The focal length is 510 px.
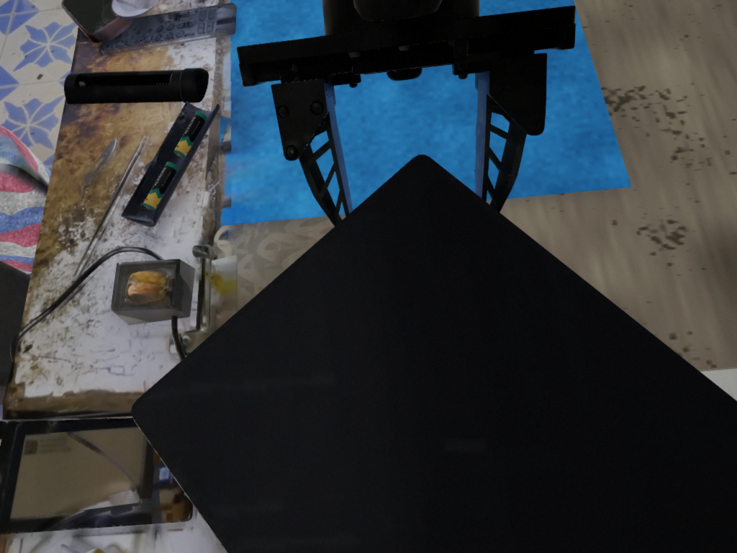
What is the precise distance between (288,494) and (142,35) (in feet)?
1.604

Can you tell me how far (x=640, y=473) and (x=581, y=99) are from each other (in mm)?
338

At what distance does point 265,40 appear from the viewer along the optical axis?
0.484 meters

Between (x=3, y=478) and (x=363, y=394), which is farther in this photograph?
(x=3, y=478)

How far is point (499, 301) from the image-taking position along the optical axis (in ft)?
0.666

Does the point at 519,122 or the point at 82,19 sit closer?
the point at 519,122

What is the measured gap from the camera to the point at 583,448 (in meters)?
0.180

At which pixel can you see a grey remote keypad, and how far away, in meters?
[190, 29], 0.496 meters

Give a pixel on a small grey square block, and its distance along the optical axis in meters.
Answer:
(146, 284), 0.381 meters

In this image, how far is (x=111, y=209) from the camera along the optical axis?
433 mm

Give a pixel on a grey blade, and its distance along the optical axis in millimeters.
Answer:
(100,161), 455 millimeters

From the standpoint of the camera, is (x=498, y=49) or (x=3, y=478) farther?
(x=3, y=478)

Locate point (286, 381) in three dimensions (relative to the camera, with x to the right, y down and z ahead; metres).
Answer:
(-0.032, 0.041, 0.200)

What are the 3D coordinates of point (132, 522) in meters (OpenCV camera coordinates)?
(-0.160, 0.167, 0.346)

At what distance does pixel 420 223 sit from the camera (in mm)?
219

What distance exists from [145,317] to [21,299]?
233 millimetres

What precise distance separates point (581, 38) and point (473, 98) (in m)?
0.113

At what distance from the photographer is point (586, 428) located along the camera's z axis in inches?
7.18

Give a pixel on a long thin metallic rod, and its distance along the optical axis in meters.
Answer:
(131, 166), 0.449 meters

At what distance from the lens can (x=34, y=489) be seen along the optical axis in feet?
1.182

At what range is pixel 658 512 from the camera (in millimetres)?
170
